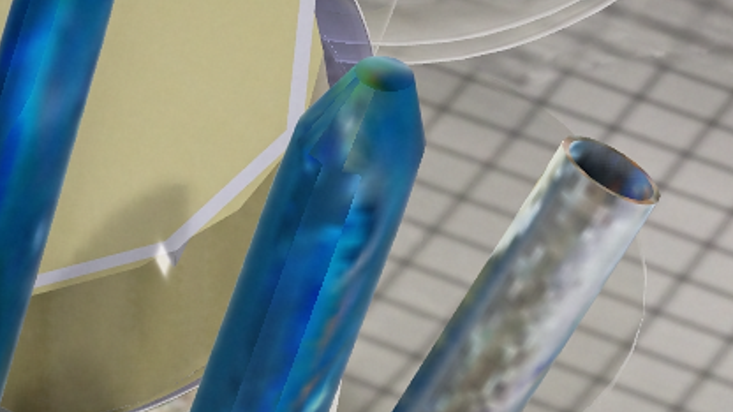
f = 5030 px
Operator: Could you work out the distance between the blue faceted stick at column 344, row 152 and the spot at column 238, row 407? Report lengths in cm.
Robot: 2cm
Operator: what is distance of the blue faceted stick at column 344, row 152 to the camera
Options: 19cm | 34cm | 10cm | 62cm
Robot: 34cm
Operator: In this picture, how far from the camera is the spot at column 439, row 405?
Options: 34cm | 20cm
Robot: 34cm
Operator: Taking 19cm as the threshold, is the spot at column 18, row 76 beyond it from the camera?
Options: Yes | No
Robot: Yes
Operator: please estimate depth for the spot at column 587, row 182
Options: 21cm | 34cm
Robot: 34cm
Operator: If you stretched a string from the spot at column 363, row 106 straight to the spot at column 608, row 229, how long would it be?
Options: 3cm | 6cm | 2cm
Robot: 2cm
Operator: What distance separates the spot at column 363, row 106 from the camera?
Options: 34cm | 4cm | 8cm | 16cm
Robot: 34cm
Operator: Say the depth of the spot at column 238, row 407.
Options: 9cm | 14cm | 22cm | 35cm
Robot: 35cm
